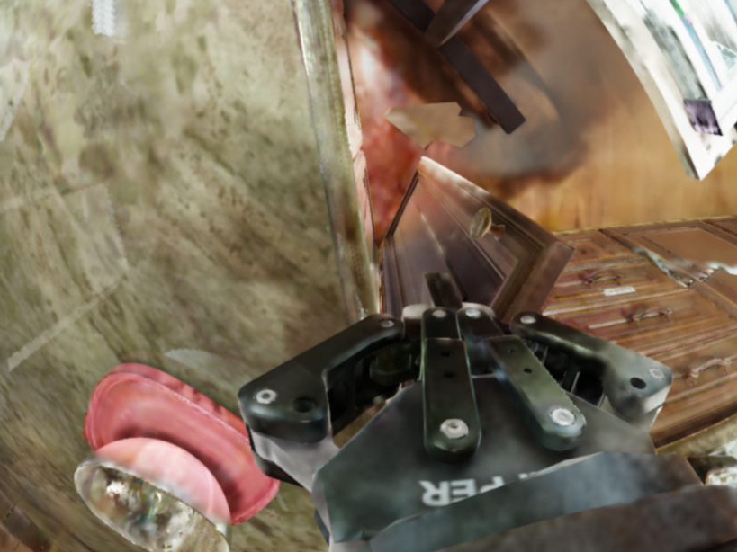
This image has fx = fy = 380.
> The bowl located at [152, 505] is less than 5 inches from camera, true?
no
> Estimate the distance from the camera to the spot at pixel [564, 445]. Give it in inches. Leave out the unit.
2.7
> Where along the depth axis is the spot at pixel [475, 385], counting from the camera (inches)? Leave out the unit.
3.8
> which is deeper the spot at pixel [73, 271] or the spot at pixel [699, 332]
spot at pixel [699, 332]
